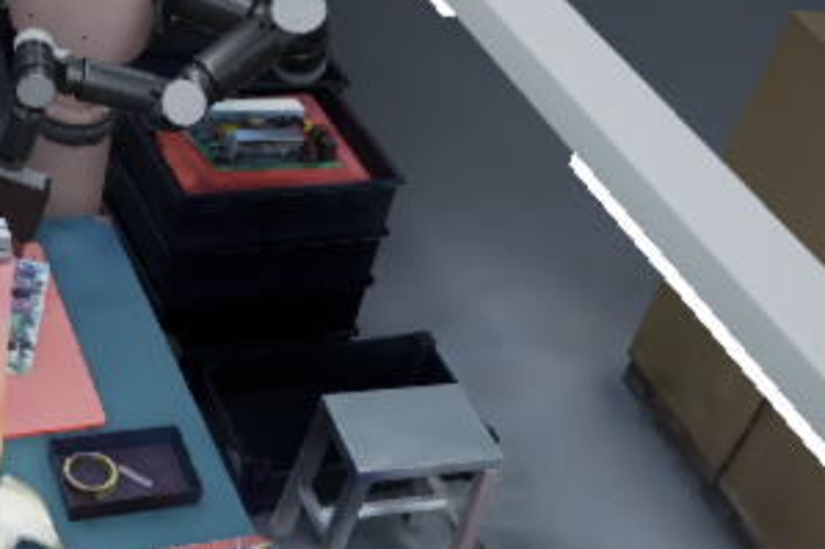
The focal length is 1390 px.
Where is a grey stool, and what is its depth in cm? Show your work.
Pixel: (382, 423)
Endpoints: (281, 498), (496, 481)
Apparent span = √((496 - 281)² + (498 - 481)²) = 216 px
Physical span ≈ 47.1 cm
Distance from the camera = focal length · physical span / apparent span = 1390 · 47.1 / 216 = 303.1 cm
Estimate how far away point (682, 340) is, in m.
3.46
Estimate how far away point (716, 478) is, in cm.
338.2
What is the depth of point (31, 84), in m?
2.01
